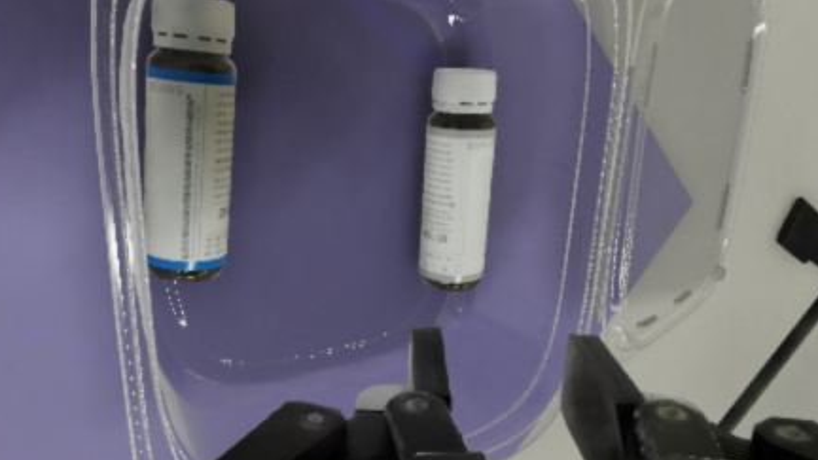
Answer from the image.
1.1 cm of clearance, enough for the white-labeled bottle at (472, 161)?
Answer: Nope.
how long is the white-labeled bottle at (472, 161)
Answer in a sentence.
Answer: I make the white-labeled bottle at (472, 161) about 6.4 cm.
